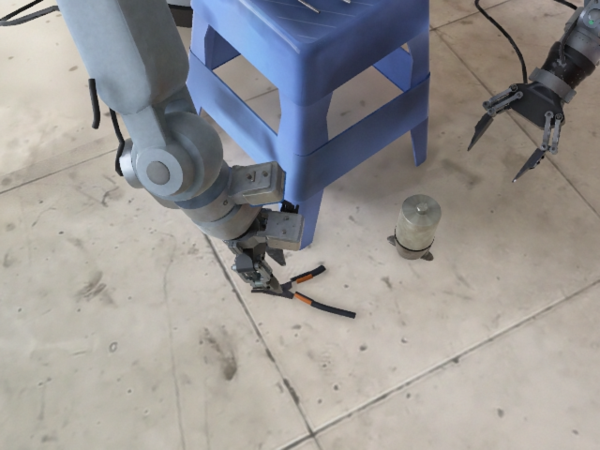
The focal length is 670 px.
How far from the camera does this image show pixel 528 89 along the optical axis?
0.980m

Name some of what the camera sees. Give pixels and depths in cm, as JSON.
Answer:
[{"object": "silver cylindrical casing", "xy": [415, 218], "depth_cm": 95.7}]

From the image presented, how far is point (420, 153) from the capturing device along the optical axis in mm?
1118

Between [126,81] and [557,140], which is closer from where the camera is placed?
[126,81]

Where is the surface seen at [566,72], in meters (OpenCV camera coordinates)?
(0.374, -0.214, 0.947)

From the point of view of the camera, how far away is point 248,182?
0.759m

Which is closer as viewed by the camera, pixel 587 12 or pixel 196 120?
pixel 196 120

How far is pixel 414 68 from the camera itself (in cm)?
95.4

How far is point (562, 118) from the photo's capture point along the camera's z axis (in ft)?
3.143

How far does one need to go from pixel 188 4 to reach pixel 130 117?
23.21 inches

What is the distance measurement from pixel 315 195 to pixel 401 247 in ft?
0.513

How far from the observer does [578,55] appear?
0.935 metres

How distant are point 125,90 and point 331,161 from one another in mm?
364

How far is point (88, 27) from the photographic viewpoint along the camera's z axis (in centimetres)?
64.2

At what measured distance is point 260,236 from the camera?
82.9 cm

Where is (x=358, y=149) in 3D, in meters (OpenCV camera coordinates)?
(0.085, -0.109, 0.979)

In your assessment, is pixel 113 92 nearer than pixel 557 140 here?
Yes

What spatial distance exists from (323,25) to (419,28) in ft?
0.531
